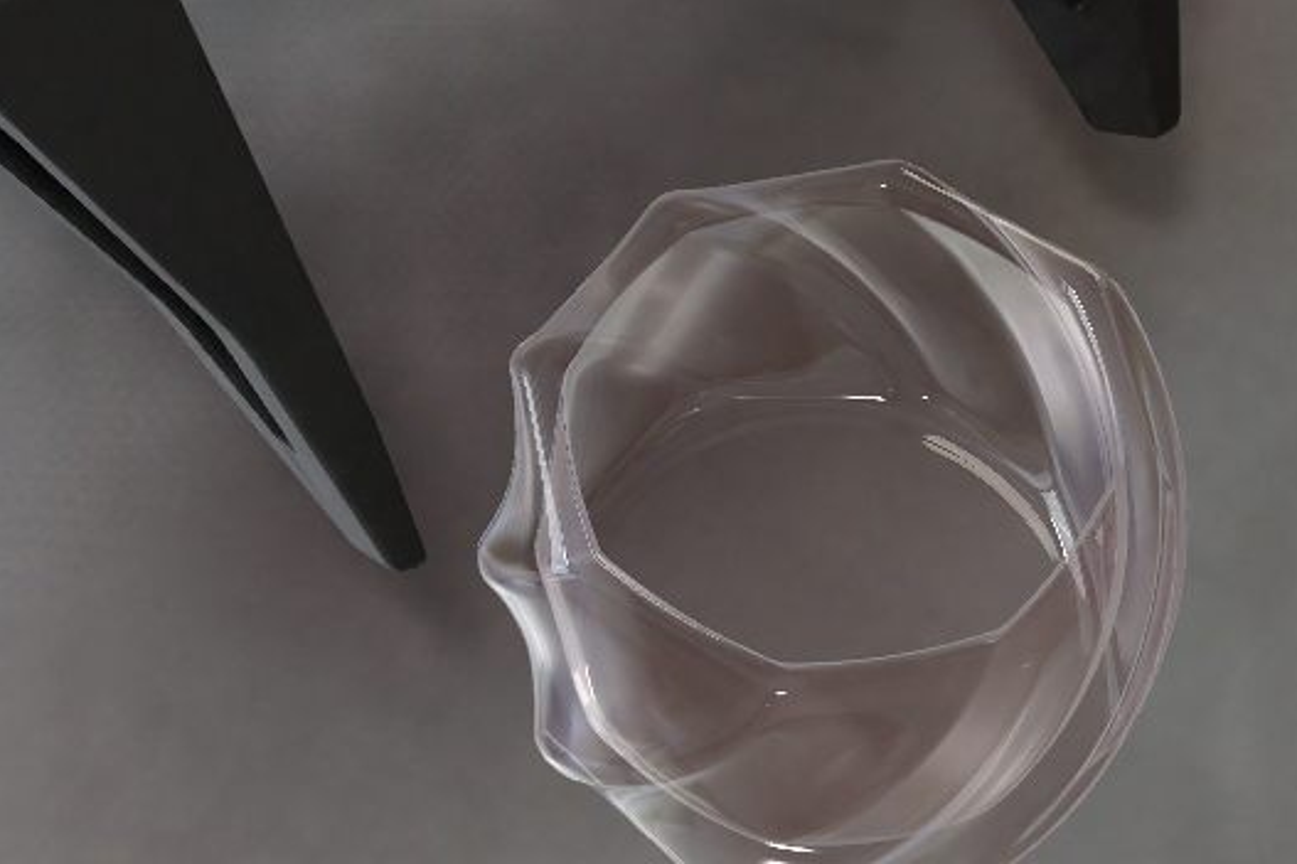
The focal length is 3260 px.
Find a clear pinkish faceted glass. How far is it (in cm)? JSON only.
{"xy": [828, 439], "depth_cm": 35.9}
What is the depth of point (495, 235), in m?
0.385
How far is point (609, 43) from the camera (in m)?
0.398
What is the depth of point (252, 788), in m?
0.350
